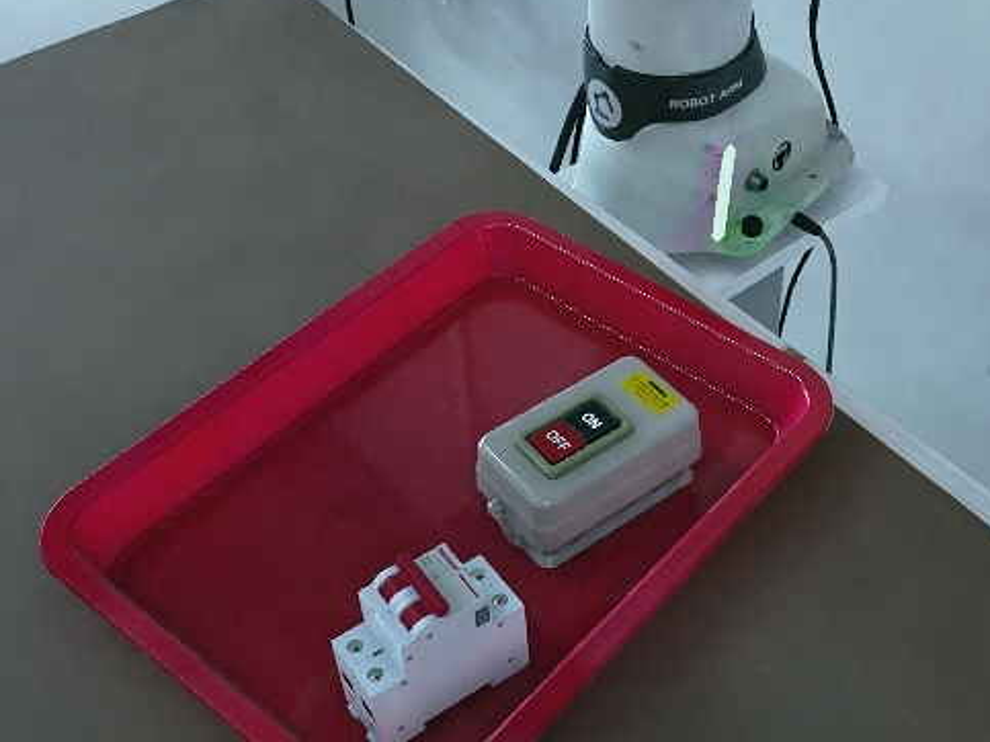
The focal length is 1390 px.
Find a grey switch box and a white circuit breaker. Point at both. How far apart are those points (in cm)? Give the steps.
Grey switch box: at (617, 462), depth ≈ 66.9 cm
White circuit breaker: at (462, 638), depth ≈ 59.8 cm
Difference across the image ≈ 9.5 cm
Depth difference = 66.9 − 59.8 = 7.1 cm
Straight-line distance = √(difference across the image² + depth difference²) = √(9.5² + 7.1²) = 11.9 cm
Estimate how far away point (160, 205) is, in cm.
89.5
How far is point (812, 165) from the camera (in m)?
1.062
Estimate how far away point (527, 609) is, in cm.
66.8
